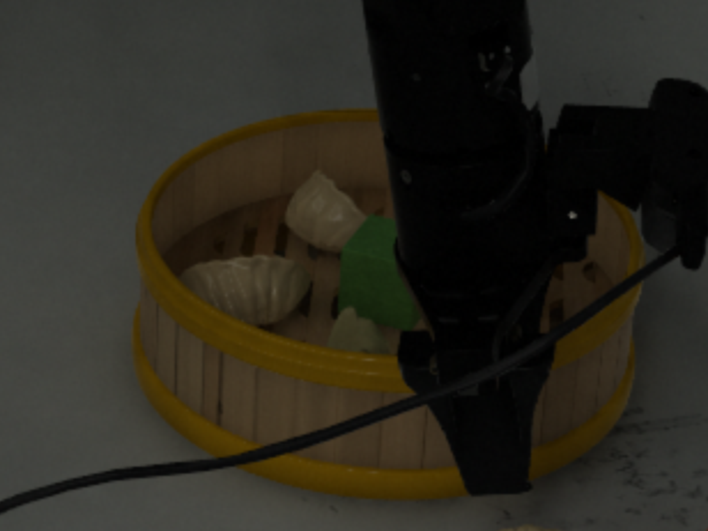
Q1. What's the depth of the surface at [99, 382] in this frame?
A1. Roughly 122.5 cm.

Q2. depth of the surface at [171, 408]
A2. Looks like 119.3 cm.

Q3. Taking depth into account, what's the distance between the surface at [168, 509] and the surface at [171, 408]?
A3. Around 5.9 cm.

